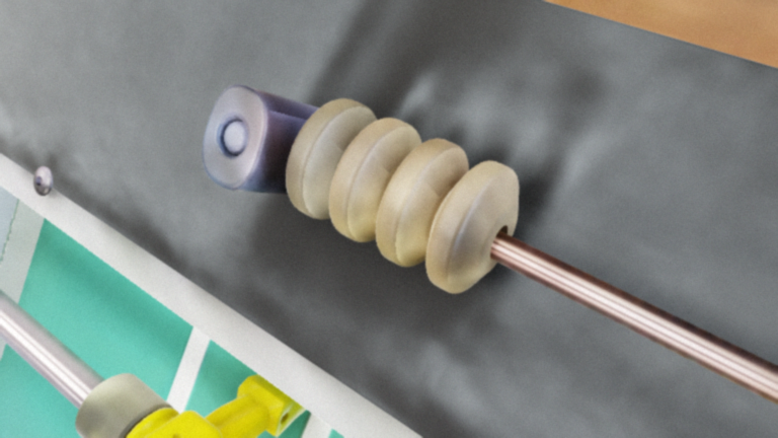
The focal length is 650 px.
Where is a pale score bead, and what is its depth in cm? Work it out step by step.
Position in the image: (464, 222)
Opposite edges: (438, 287), (506, 166)
Size in pixels = sqrt((506 - 438)**2 + (287 - 166)**2) = 139 px
Physical size ~ 2.9 cm
Depth = focal length * physical size / size in pixels = 650 * 2.9 / 139 = 13.6 cm
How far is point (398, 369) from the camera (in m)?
0.174
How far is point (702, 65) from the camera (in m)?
0.141
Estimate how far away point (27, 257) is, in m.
0.427
